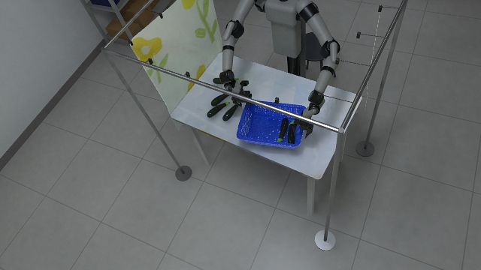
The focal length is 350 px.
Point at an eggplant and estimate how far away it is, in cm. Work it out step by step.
Location: (221, 106)
Edges: (207, 116), (226, 102)
Apparent size = sqrt((226 - 207)**2 + (116 - 102)**2) = 24 px
True size ~ 15.5 cm
Distance from the camera = focal length * true size / apparent size = 350 * 15.5 / 24 = 226.0 cm
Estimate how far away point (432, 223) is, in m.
2.375
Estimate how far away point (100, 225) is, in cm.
275.3
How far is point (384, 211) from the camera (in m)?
2.468
